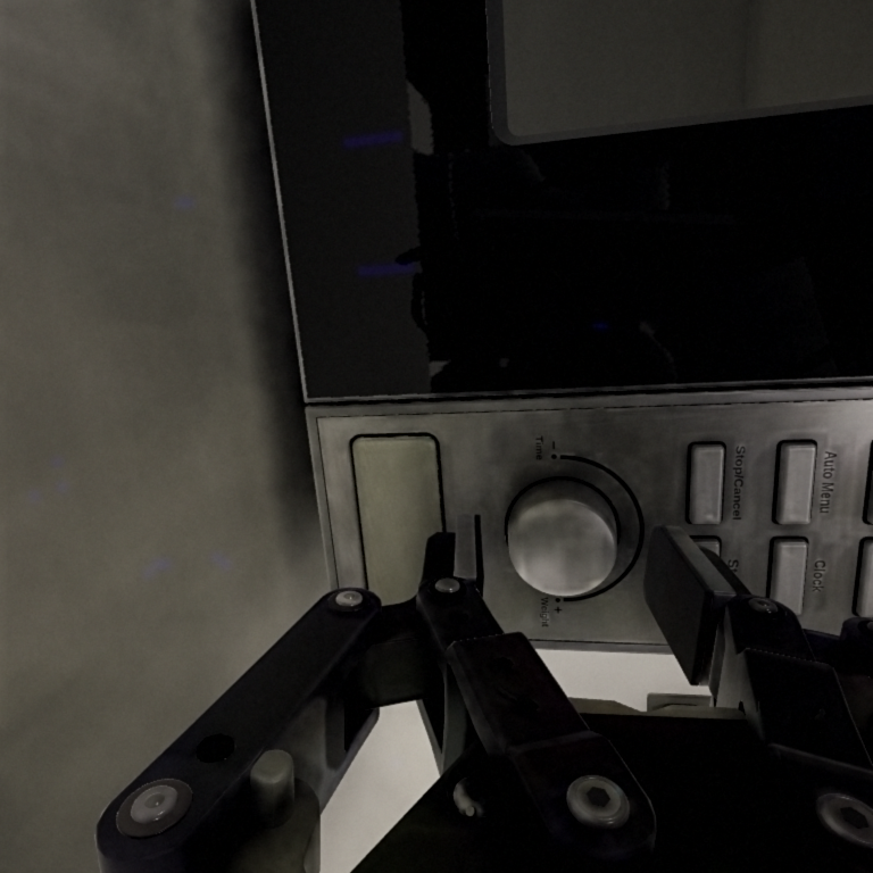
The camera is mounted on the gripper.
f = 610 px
> Please tell me if, in the camera image, the end effector must shift up or down to be aimed at the surface at (545, 621). Reply in plain English.
Looks like down.
> Please tell me if, in the camera image, the end effector must shift up or down to be aimed at the surface at (231, 312). Reply in plain English.
Looks like up.
> Please tell me if, in the camera image, the end effector must shift up or down to be aimed at the surface at (218, 174). Reply in plain English.
Looks like up.
> Based on this wrist cam shot, is the surface at (218, 174) left of where the TCP is now? Yes or no?
Yes
> Along the approach direction, how far must the gripper still advance to reach the surface at (231, 312)? Round it. Reply in plain English.
Roughly 2 centimeters.
> In which lateral direction, left or right, does the surface at (231, 312) sit relative to the gripper? Reply in plain English.
For the surface at (231, 312), it's left.
> At what distance from the camera does the surface at (218, 174) appear? Round it. Reply in plain English.
About 17 centimeters.
